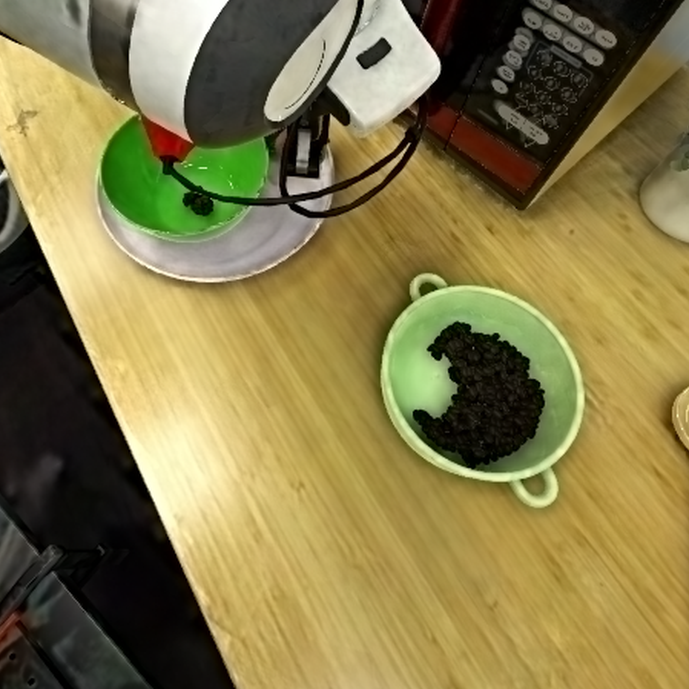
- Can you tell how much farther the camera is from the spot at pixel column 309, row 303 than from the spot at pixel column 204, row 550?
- about 2.8 inches
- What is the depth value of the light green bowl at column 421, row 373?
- about 19.4 inches
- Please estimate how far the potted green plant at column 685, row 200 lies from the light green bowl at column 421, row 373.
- about 11.8 inches
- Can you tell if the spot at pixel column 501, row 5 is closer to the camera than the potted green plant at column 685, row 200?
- yep
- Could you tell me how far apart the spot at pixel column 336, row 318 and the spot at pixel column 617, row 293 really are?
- about 10.6 inches
